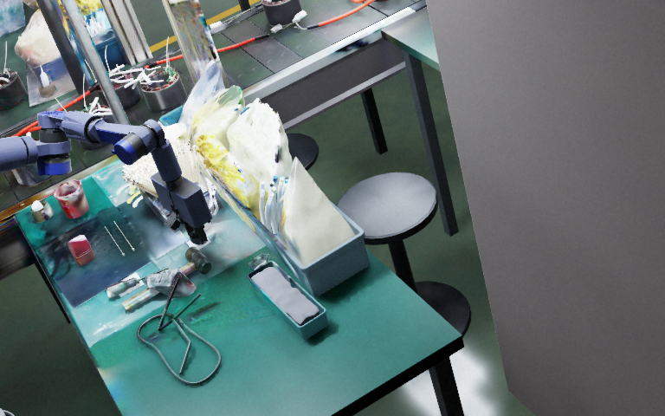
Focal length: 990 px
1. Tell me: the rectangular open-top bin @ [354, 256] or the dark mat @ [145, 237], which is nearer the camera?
The rectangular open-top bin, it seems.
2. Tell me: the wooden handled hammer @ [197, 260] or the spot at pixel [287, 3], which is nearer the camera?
The wooden handled hammer @ [197, 260], it seems.
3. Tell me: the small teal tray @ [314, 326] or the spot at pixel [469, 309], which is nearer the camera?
The small teal tray @ [314, 326], it seems.
